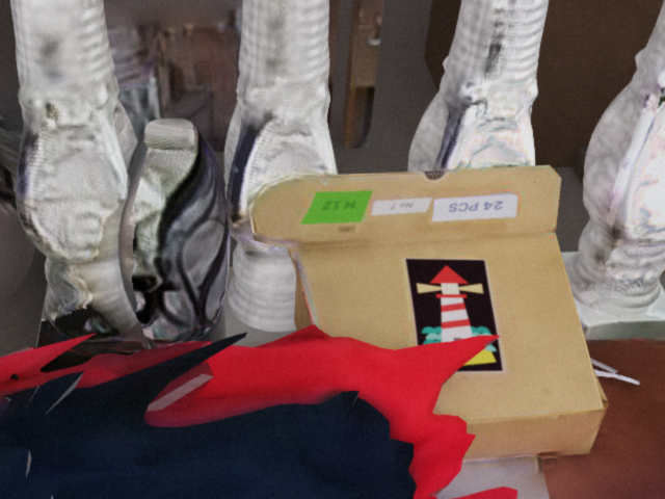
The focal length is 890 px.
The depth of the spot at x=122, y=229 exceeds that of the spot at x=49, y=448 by 14.6 cm.
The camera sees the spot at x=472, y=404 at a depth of 80.5 cm.
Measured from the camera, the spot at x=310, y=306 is 85.8 cm away.
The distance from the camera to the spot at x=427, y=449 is 77.2 cm.
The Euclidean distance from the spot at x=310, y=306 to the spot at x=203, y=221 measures 13.1 cm.
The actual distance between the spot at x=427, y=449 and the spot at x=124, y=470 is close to 25.8 cm.
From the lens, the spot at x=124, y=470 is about 69.3 cm away.
